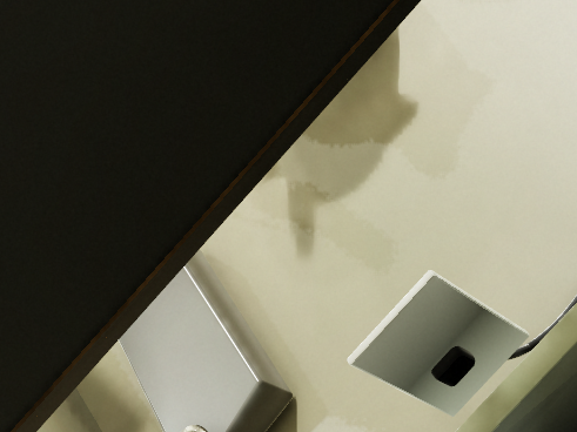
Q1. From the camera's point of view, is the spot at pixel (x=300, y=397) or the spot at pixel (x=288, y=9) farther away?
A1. the spot at pixel (x=300, y=397)

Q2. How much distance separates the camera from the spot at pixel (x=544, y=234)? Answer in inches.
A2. 44.2 in

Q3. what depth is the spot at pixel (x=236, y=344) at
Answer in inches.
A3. 47.2 in

